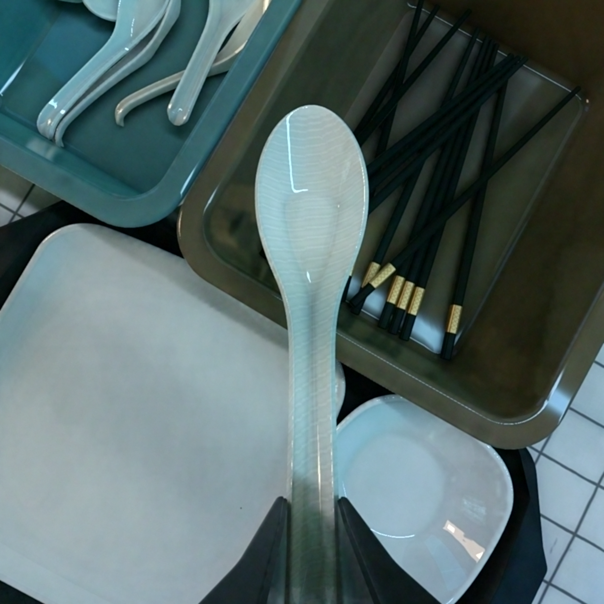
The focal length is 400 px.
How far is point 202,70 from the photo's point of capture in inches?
11.27

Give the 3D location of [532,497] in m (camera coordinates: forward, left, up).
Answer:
(0.266, -0.154, -0.130)

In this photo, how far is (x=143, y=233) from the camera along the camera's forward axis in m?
0.291

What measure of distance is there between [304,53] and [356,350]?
0.166 metres

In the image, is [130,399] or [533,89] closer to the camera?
[130,399]

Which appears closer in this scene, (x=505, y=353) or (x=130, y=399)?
(x=505, y=353)

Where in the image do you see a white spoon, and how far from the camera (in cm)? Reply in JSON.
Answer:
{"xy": [313, 150], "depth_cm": 14.7}

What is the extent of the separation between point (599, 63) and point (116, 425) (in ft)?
1.413

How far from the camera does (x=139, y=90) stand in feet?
0.966

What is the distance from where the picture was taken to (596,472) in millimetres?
293

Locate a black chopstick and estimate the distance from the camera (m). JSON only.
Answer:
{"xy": [367, 120], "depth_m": 0.296}

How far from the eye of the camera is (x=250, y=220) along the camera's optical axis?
0.850 feet

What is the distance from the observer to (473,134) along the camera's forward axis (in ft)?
1.002

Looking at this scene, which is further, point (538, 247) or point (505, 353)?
point (538, 247)

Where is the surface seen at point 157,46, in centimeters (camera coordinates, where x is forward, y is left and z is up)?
(29.8, 10.8, 19.2)

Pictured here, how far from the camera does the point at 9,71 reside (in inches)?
11.78

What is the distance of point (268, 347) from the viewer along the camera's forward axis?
282mm

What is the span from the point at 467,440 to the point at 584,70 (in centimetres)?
28.4

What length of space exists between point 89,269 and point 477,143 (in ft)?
0.990
